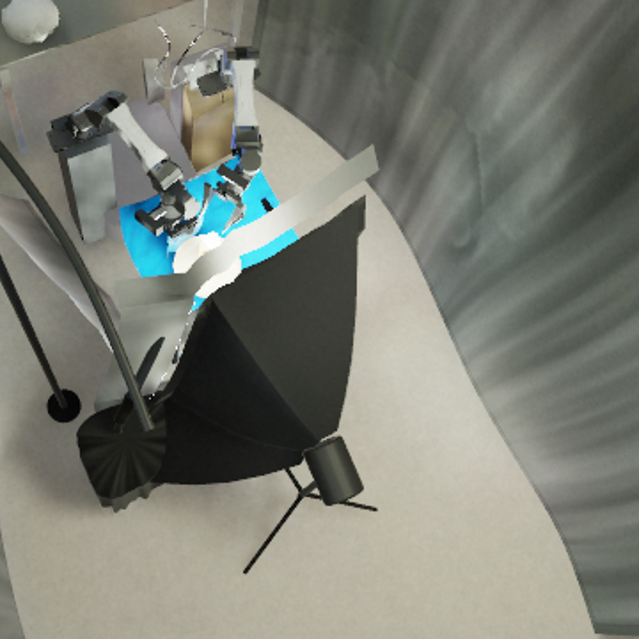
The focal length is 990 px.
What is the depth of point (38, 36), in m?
3.135
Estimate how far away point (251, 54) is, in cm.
267.4
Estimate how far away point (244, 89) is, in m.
2.672
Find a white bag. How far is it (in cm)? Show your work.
Position in the image: (32, 20)
Edge pixels: (2, 21), (58, 21)
Apparent span = 58 - 2 = 56 px
Physical span ≈ 17.6 cm
Distance = focal length · physical span / apparent span = 990 · 17.6 / 56 = 311.1 cm
